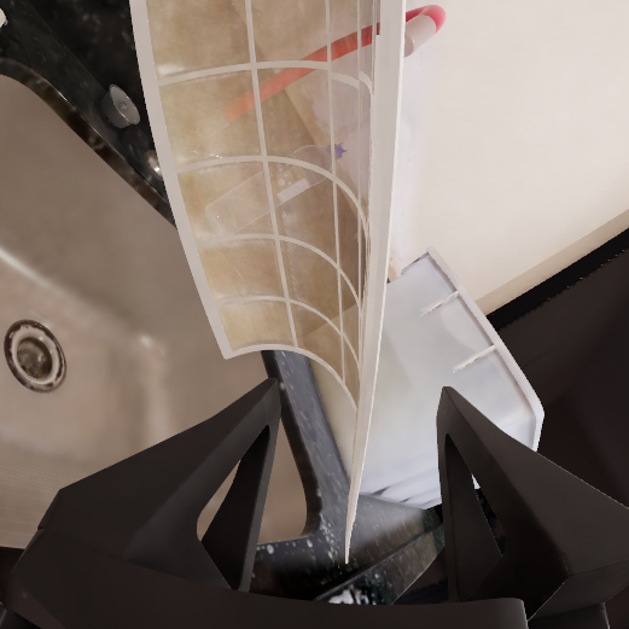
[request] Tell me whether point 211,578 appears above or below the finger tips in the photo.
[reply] below
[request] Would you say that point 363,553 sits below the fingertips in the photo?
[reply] yes
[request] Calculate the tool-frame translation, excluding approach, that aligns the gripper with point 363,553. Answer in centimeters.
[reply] right 0.1 centimeters and down 38.0 centimeters
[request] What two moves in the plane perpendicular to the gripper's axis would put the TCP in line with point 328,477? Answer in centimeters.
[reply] left 4.6 centimeters and down 32.5 centimeters
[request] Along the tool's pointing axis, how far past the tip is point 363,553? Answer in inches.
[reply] 4.9 inches
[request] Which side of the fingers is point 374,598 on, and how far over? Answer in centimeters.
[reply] right 1.4 centimeters
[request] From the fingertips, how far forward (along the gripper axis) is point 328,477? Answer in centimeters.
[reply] 20.6 centimeters
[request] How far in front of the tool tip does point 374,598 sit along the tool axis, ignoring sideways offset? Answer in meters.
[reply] 0.045 meters
